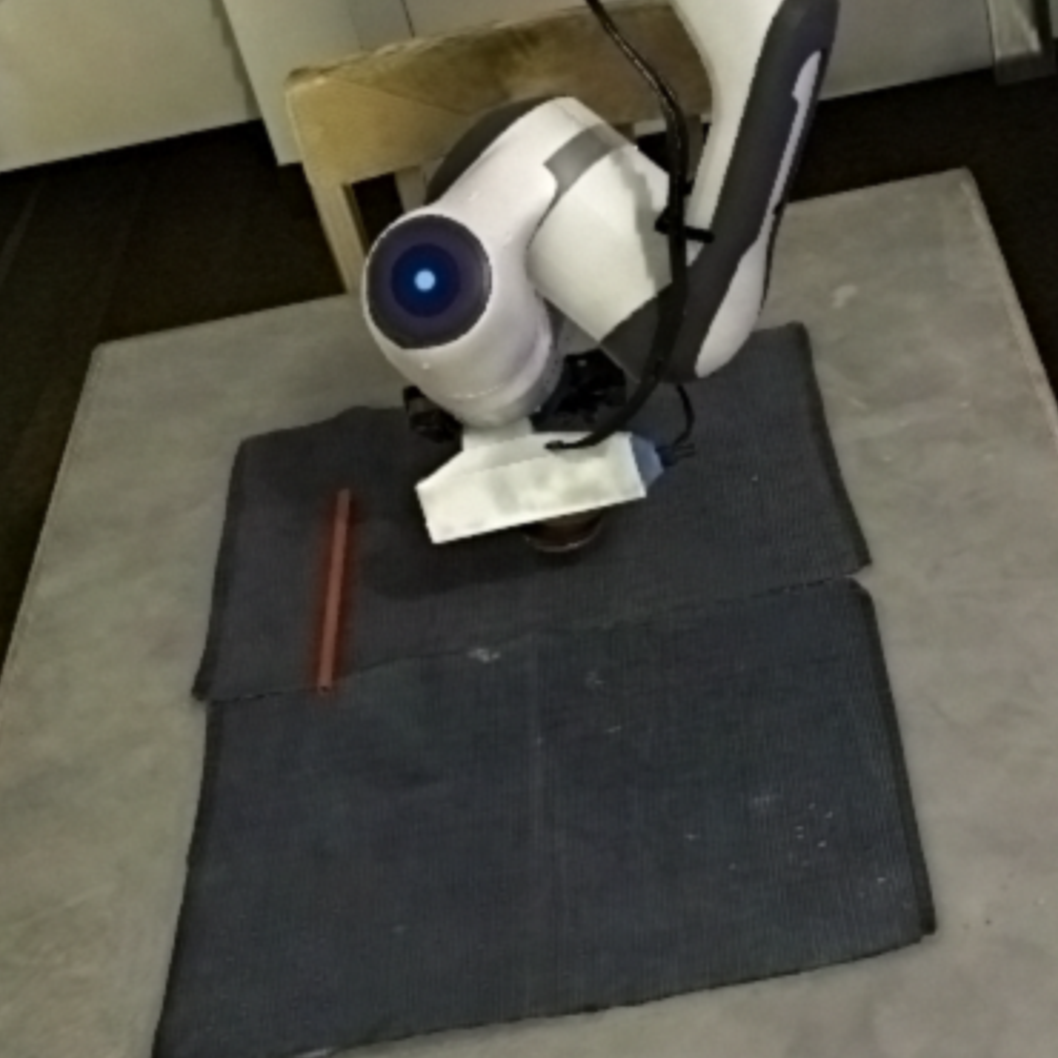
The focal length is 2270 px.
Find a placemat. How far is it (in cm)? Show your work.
Position in the image: (616, 859)
Edges: (183, 890), (905, 761)
Size in the image = sqrt((905 - 183)**2 + (890 - 761)**2) = 733 px
Real size ~ 43.5 cm
Distance from the camera = focal length * real size / size in the image = 2270 * 43.5 / 733 = 134.7 cm
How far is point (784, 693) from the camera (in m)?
1.403
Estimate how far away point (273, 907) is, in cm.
132.4
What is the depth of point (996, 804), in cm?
129.9
